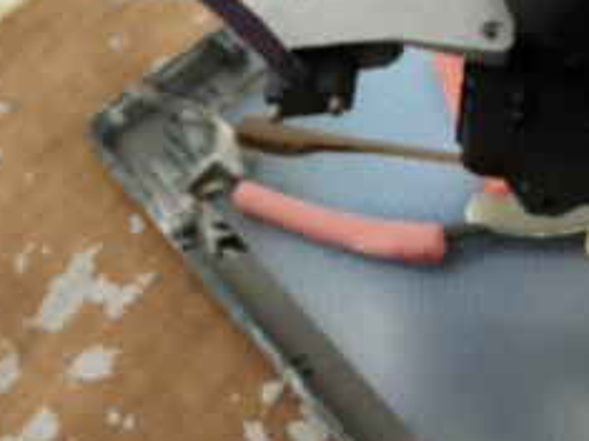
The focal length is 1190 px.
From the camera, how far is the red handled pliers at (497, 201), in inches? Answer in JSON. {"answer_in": 18.8}
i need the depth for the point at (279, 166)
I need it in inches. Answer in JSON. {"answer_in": 20.7}
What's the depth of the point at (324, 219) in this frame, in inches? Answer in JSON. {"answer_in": 19.3}
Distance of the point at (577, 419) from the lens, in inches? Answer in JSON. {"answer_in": 17.4}
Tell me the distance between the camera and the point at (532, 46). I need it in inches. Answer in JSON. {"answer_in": 11.5}
